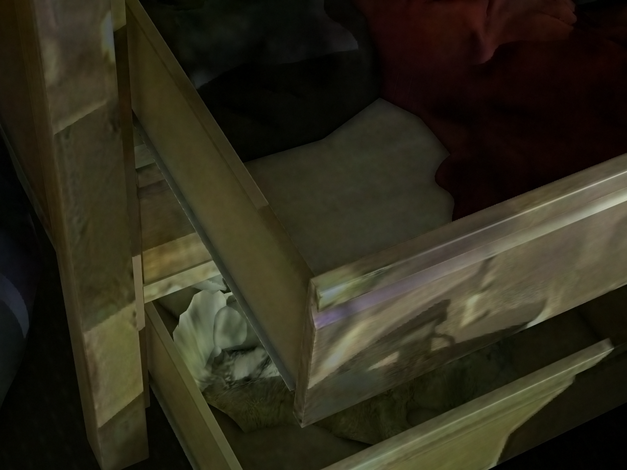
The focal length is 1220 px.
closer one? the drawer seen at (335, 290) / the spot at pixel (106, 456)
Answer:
The drawer seen at (335, 290) is nearer.
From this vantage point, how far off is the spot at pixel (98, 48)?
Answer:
1014 millimeters, roughly.
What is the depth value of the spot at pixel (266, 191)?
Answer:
It's 1166 millimeters away.
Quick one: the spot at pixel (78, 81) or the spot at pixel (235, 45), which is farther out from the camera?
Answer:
My answer is the spot at pixel (235, 45).
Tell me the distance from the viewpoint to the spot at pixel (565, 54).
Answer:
Roughly 1165 millimeters.
